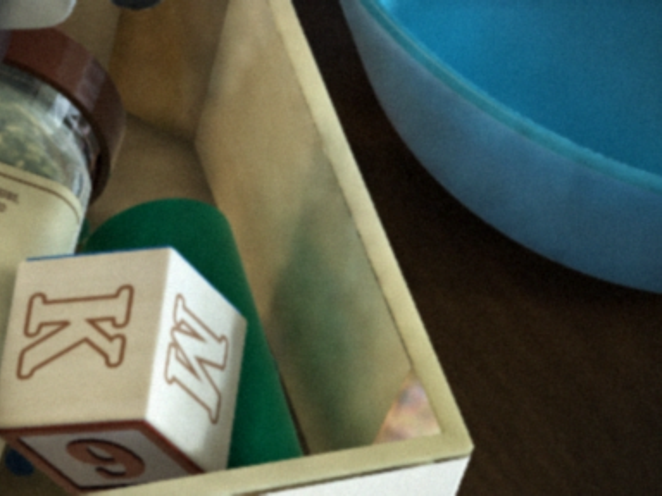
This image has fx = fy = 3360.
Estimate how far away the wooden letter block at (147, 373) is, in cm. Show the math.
Physical size ~ 4.0 cm
Opposite edges: (3, 353), (237, 386)
Size in pixels = sqrt((237 - 3)**2 + (386 - 353)**2) = 236 px
Distance from the camera = focal length * physical size / size in pixels = 3360 * 4.0 / 236 = 56.9 cm
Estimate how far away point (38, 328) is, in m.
0.554
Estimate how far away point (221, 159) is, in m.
0.636
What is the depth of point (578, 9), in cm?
69.2
